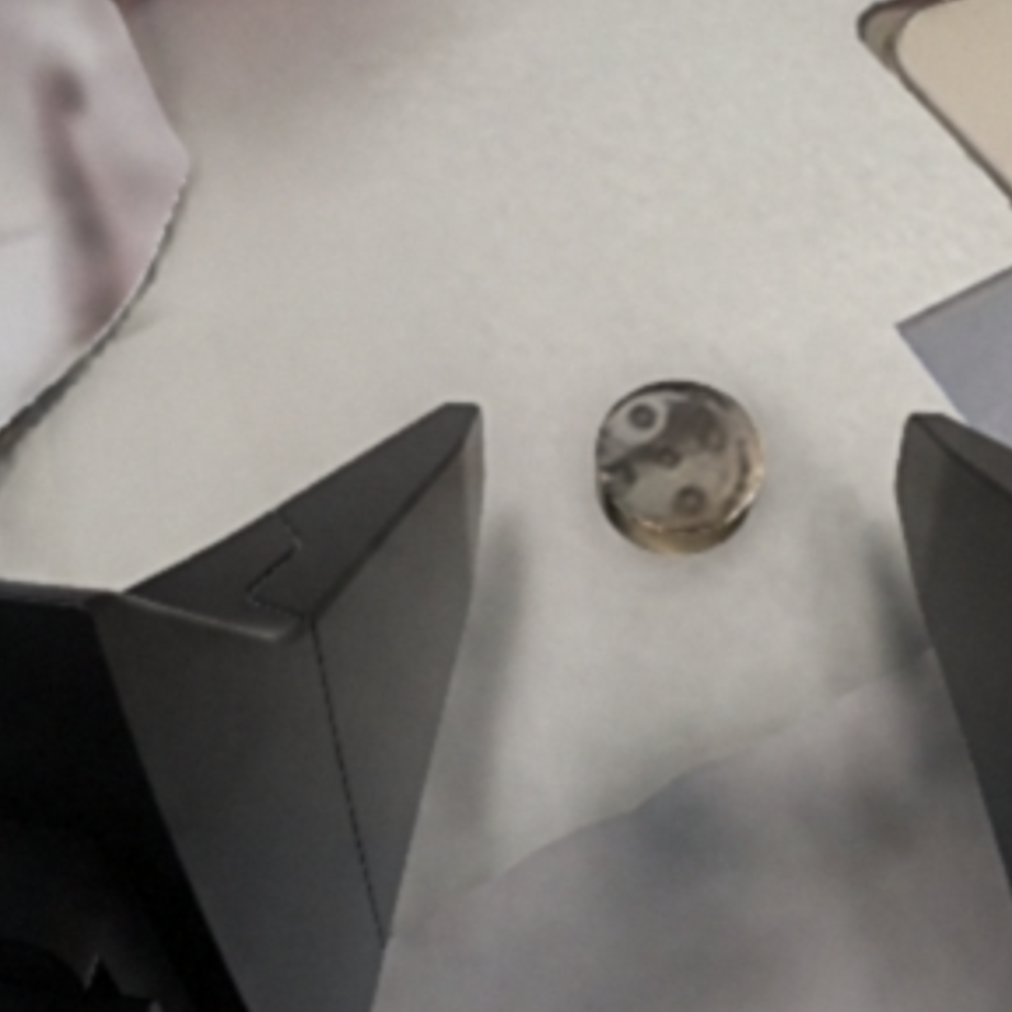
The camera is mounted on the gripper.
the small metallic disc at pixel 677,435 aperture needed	2.1 centimetres
